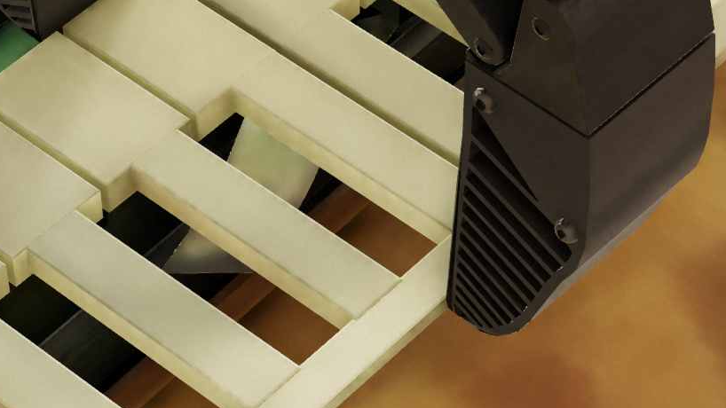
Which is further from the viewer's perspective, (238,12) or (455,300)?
(238,12)

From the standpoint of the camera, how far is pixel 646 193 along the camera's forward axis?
412 millimetres

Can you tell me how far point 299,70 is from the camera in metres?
0.473

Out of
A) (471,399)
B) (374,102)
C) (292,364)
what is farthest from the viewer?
(471,399)

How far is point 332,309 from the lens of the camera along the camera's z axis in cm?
44.2

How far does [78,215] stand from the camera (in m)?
0.453

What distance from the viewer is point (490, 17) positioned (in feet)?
1.285

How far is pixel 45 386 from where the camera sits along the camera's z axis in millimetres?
431

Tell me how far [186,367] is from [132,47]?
0.067 metres

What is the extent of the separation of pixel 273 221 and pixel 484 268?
4.0 centimetres

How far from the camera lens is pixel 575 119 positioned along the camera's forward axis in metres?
0.390

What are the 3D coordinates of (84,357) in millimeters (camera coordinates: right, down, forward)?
(-48, 26, 507)

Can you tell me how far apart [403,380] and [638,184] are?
0.121m

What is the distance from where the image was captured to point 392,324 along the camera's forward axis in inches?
17.26

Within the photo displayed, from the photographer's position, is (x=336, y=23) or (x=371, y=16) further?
(x=371, y=16)

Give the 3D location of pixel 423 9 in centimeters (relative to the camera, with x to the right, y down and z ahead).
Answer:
(1.0, -3.2, 48.6)

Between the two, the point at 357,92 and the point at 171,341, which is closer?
the point at 171,341

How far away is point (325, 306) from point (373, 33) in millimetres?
134

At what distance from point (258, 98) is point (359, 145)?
0.019m

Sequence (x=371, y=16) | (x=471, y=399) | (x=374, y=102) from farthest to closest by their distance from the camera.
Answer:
(x=371, y=16)
(x=471, y=399)
(x=374, y=102)

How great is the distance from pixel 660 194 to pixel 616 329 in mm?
111

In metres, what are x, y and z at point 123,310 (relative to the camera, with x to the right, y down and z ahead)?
(-0.036, 0.016, 0.440)

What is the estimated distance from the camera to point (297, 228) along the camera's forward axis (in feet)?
1.479
